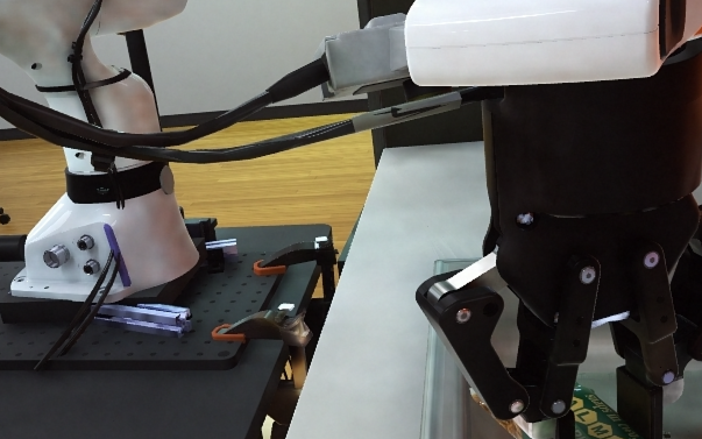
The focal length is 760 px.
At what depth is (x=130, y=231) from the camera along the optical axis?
84.2cm

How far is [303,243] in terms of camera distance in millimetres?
974

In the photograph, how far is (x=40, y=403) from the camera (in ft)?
2.401

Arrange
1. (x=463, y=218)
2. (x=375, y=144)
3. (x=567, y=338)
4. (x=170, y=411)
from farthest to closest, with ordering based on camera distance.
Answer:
(x=375, y=144)
(x=463, y=218)
(x=170, y=411)
(x=567, y=338)

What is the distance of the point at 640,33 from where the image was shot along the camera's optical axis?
0.177 m

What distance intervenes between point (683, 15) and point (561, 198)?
69 mm

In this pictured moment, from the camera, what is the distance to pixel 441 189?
117.5 cm

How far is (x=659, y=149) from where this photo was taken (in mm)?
243

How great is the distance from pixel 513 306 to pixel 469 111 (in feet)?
1.875

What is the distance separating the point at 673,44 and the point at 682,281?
0.150m

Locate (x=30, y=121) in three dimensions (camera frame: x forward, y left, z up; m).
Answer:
(0.264, 0.113, 0.034)

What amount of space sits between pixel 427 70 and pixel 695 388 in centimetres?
73.9

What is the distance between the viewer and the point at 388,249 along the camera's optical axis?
0.978 meters

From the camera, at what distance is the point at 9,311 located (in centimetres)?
87.1

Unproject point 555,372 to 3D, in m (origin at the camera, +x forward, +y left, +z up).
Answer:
(0.290, -0.077, -0.057)

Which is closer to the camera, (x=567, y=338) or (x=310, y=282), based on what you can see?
(x=567, y=338)

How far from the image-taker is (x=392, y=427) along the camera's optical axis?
63.0 cm

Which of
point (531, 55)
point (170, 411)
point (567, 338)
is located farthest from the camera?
point (170, 411)

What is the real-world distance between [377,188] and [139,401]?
594mm

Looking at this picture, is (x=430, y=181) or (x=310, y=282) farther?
(x=430, y=181)

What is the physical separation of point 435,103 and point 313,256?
72.1 centimetres

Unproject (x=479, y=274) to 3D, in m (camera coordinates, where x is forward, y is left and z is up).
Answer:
(0.277, -0.046, -0.020)

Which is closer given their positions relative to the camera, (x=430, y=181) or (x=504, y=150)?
(x=504, y=150)
